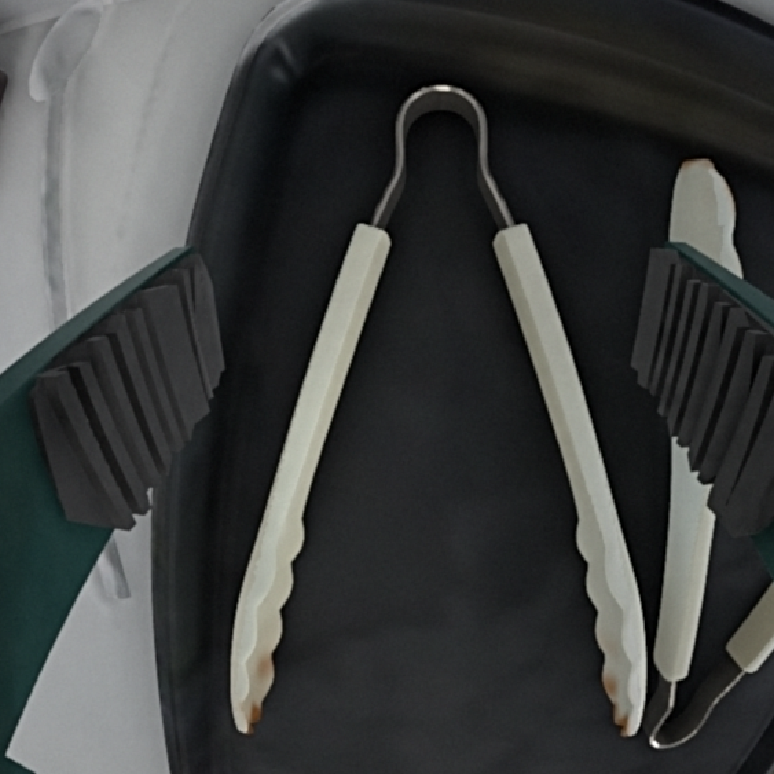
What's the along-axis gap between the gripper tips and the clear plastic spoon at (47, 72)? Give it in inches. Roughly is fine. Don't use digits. Four inches
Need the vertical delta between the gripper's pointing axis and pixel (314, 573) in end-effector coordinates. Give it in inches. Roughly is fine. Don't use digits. Down: four inches
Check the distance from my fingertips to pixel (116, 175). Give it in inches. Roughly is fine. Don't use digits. Five inches
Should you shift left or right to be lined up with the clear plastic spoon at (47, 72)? Left
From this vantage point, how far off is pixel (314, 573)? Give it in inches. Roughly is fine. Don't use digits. Six inches
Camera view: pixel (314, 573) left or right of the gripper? Left
